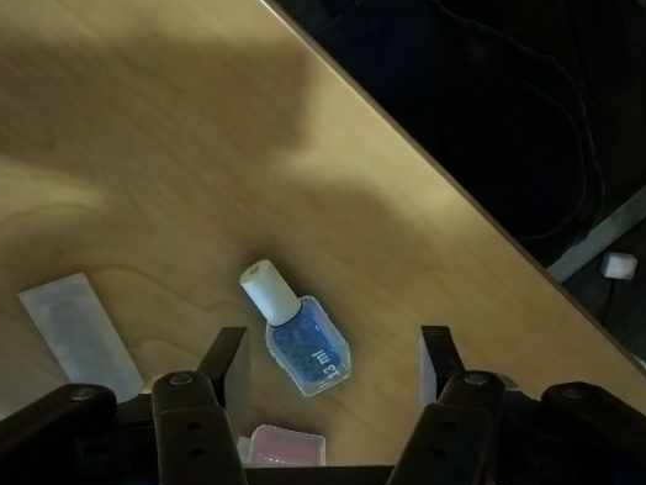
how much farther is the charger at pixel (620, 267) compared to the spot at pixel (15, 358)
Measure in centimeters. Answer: about 78.8 cm
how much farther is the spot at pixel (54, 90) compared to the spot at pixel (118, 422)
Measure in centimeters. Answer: about 16.2 cm
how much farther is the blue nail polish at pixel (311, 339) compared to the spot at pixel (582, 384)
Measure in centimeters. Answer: about 18.5 cm
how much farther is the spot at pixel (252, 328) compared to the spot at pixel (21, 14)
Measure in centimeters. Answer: about 6.5 cm
